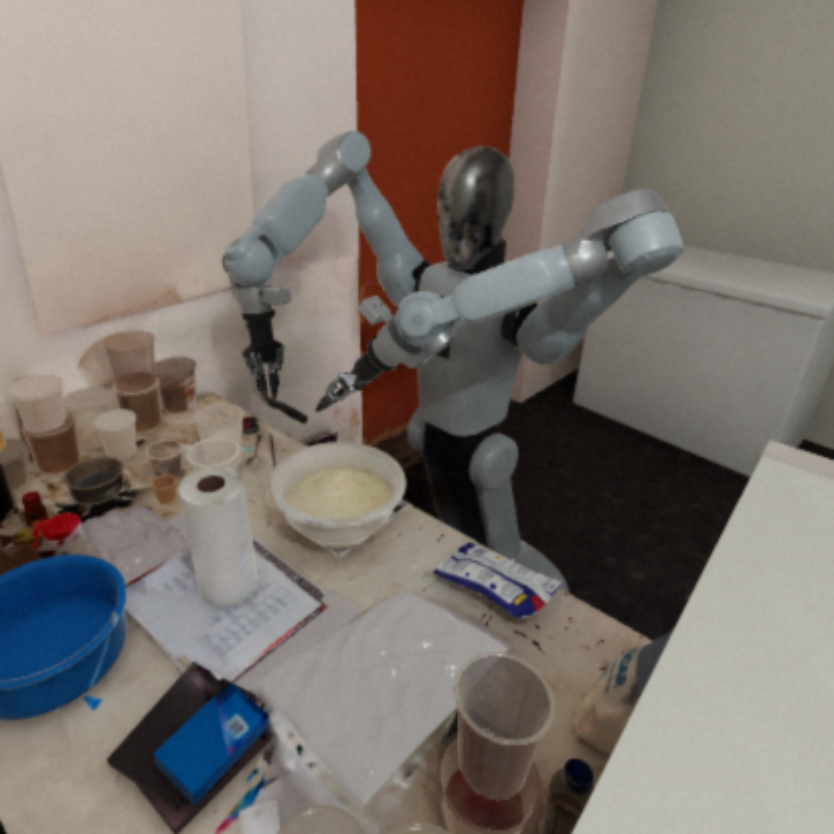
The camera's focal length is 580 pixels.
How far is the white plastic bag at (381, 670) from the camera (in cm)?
88.6
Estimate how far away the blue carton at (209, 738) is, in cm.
76.7
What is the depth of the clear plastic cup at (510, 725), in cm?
62.4
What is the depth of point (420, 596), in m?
1.043
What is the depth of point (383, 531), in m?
1.195
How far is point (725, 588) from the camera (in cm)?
41.1
